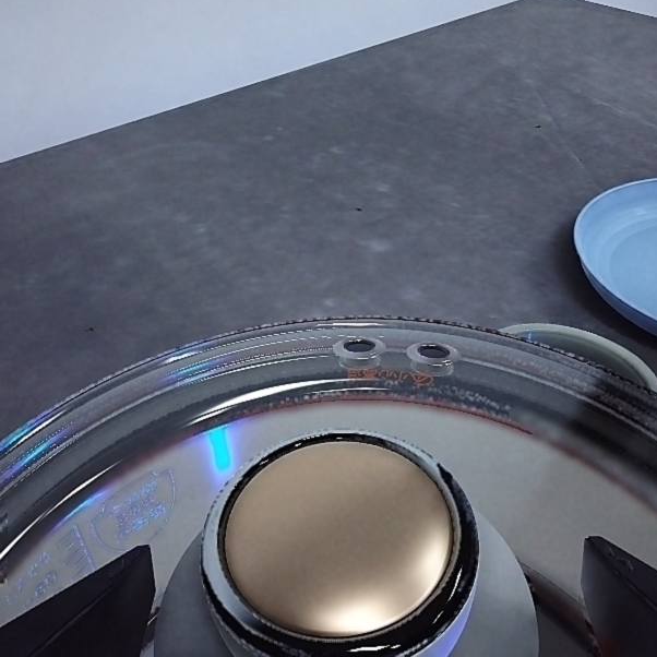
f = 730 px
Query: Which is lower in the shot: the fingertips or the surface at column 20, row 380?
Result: In the shot, the fingertips appear lower than the surface at column 20, row 380.
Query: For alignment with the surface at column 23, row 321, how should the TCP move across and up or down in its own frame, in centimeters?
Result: The in-plane displacement from the gripper axis to the surface at column 23, row 321 amounts to 22.3 cm to the left and 4.0 cm down.
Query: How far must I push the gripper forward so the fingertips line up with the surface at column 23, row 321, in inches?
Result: Along where the gripper points, the separation between its tips and the surface at column 23, row 321 is 13.4 in.
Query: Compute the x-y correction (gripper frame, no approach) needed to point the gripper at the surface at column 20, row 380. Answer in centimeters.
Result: In gripper coordinates, pointing the fingers straight at the surface at column 20, row 380 calls for a shift of 20.4 cm to the left and 6.3 cm down.
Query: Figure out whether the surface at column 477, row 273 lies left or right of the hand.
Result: The lateral correction needed for the surface at column 477, row 273 is to the right.
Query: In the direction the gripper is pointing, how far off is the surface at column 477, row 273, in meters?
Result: Only counting the approach direction, the surface at column 477, row 273 is forward of the fingertip plane by 0.380 m.
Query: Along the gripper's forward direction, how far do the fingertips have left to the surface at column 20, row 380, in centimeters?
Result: The axial distance from the jaws to the surface at column 20, row 380 is 29.0 cm.
